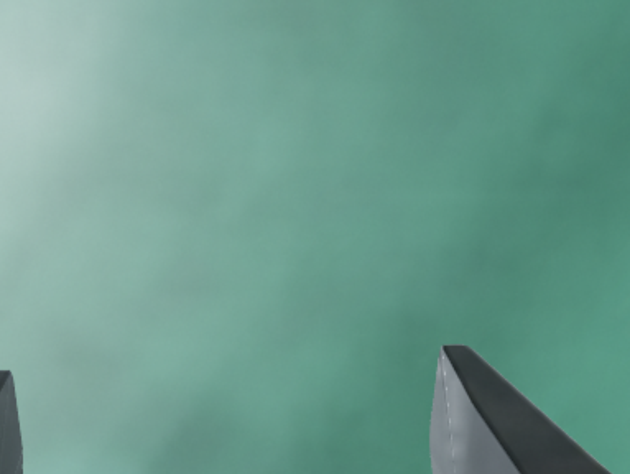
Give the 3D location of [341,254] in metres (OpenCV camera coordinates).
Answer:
(0.004, 0.003, 0.191)

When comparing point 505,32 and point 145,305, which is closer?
point 505,32

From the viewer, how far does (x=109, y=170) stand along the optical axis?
0.182 metres

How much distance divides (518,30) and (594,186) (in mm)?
30

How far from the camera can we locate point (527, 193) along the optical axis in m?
0.187

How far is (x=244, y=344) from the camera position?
19.9 cm

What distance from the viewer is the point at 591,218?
19.0 centimetres

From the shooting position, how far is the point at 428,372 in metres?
0.204

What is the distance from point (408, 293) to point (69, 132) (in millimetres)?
61

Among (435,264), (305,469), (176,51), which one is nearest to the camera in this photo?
(176,51)

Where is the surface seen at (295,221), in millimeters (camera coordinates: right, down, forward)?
(-3, -3, 188)

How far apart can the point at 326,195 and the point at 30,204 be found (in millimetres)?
47

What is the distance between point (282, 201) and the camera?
7.33 inches

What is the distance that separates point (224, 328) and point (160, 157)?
33mm

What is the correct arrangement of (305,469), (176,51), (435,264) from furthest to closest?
1. (305,469)
2. (435,264)
3. (176,51)

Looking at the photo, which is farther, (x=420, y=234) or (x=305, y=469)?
(x=305, y=469)

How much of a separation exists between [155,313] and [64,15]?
0.175 ft

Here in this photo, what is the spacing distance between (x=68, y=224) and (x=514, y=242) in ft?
0.235

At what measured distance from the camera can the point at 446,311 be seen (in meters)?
0.198

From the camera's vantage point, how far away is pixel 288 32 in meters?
0.172

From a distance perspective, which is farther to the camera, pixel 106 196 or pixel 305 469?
pixel 305 469

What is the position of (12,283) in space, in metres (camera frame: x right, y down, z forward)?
(-0.050, 0.008, 0.191)

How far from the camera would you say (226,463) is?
21.2cm
